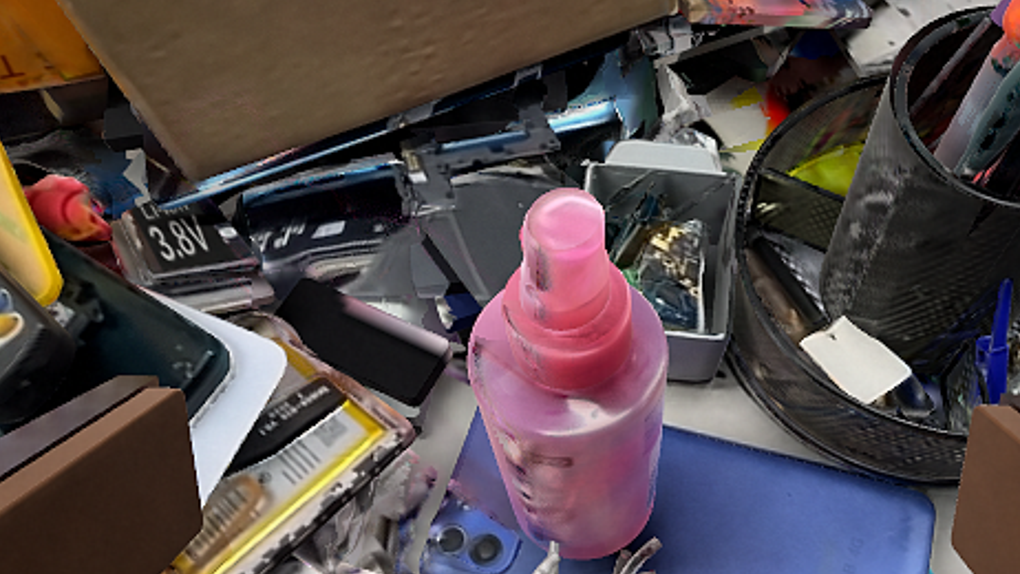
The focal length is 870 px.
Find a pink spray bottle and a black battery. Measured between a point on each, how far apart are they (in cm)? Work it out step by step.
Pink spray bottle: pixel (575, 440), depth: about 19.8 cm
Black battery: pixel (186, 230), depth: about 29.8 cm
Difference in the image plane: about 15.2 cm
Depth difference = 29.8 - 19.8 = 10.0 cm
Straight-line distance = sqrt(difference in the image plane^2 + depth difference^2) = sqrt(15.2^2 + 10.0^2) = 18.2 cm
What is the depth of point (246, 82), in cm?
26.3
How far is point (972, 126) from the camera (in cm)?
22.0
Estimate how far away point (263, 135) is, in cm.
28.2
